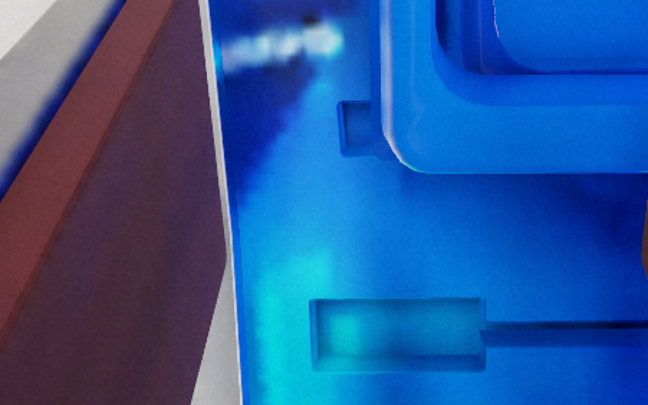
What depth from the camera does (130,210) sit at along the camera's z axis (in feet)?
0.180

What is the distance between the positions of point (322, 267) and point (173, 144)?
0.131 m

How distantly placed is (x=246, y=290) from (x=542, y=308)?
0.172 ft

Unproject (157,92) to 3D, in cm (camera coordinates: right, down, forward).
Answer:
(-0.9, -0.6, 6.1)

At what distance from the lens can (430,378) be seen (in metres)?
0.199

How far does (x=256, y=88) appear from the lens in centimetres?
18.7

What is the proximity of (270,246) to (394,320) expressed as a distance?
2.8cm

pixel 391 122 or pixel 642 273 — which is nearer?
pixel 391 122

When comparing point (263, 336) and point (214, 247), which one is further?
point (263, 336)

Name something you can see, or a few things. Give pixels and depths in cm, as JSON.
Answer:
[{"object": "blue trays", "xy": [513, 114], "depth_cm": 13.5}]

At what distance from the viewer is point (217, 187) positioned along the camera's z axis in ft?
0.261

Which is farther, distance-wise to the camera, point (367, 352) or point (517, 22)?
point (367, 352)

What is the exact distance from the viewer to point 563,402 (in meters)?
0.198

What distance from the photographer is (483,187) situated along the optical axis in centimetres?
18.9

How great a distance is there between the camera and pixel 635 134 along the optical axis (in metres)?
0.135

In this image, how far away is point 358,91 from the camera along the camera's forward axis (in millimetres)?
186

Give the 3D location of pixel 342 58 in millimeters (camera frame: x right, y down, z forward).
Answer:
(3, -24, 185)
